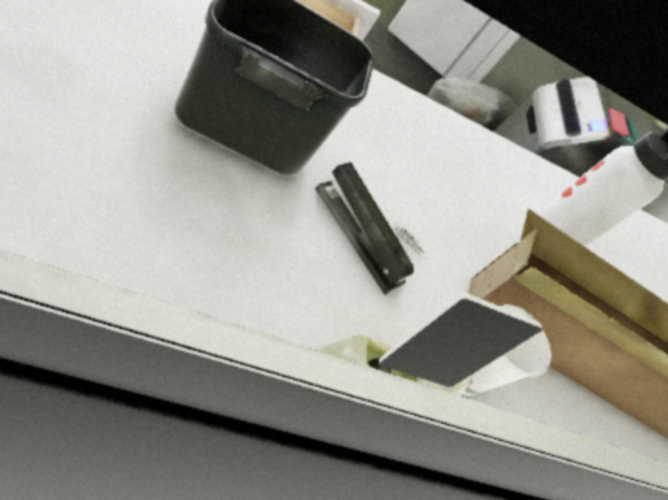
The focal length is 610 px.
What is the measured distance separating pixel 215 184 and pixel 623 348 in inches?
21.66

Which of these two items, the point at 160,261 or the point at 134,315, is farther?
the point at 160,261

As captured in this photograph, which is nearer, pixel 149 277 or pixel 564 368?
pixel 149 277

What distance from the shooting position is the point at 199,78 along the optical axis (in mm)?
682

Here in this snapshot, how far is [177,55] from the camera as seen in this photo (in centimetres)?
81.5

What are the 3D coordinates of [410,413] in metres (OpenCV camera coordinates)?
(0.071, 0.149, 0.567)

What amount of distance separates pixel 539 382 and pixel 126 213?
21.86 inches

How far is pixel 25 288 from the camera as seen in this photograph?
472 millimetres

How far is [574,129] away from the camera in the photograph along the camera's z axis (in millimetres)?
1913

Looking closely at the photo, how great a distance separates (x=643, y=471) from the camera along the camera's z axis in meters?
0.669

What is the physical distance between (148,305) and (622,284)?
0.601 meters

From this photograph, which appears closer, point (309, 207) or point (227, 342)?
point (227, 342)

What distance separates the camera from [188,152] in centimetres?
73.8

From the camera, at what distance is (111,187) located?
0.666m

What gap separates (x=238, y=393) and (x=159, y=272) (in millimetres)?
162

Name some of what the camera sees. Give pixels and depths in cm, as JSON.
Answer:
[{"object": "white water bottle", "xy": [580, 205], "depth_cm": 88.6}, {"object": "black stapler", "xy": [390, 266], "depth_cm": 75.0}, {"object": "brown box", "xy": [623, 368], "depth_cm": 79.2}, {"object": "black bin", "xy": [253, 83], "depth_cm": 67.0}]

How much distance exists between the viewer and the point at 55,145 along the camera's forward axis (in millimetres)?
662

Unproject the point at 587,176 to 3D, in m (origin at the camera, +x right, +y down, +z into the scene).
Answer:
(0.380, -0.110, 0.882)
